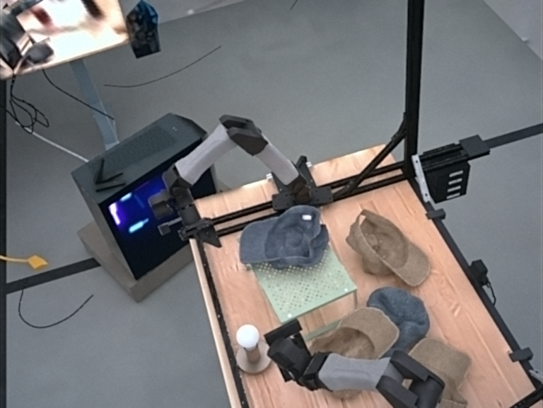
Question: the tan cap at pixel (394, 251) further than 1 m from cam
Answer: yes

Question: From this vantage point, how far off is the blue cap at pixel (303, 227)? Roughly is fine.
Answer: 1.9 m

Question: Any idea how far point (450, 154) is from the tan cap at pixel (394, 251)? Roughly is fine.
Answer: 0.5 m

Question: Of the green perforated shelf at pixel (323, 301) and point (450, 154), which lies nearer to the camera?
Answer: the green perforated shelf at pixel (323, 301)

